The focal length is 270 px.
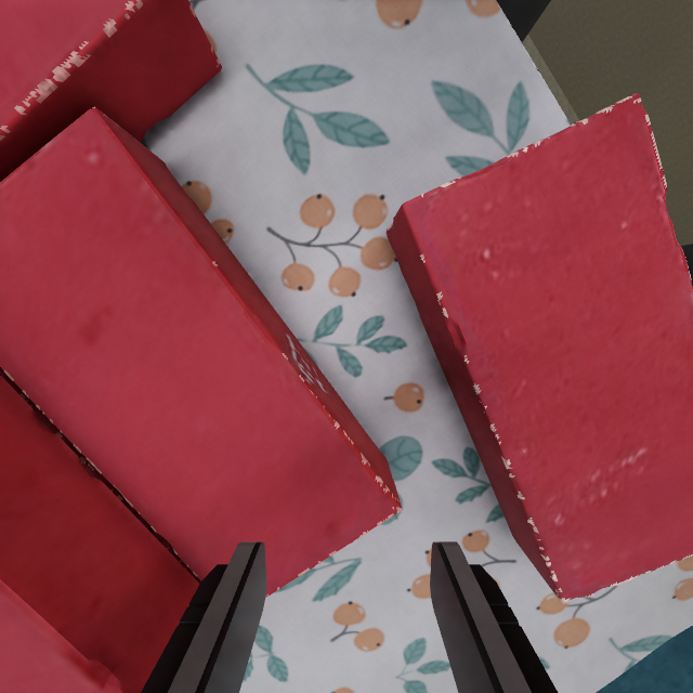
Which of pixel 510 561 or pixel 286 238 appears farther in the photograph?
pixel 510 561

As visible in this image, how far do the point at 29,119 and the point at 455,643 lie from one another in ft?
0.797

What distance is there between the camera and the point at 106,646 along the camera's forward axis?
106 millimetres

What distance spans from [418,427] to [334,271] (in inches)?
4.74

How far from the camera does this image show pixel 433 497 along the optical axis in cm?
20.0

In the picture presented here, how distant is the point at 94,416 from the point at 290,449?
0.097 metres

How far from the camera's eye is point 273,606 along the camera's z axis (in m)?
0.210

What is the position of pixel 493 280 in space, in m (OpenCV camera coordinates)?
(0.069, -0.031, 0.129)

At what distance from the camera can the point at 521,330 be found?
0.132 meters

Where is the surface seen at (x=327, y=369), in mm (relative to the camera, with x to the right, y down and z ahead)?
(-13, 16, 184)

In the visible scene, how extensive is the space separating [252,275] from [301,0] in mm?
154

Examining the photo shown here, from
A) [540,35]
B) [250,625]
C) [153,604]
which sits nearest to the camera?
[250,625]

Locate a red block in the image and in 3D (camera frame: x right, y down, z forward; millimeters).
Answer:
[519,319], at (83, -13, 132)

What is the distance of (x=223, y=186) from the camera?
0.551 ft

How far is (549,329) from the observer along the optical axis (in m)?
0.133

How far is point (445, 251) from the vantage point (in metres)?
0.126

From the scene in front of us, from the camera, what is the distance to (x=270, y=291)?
0.176m

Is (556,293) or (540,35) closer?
(556,293)
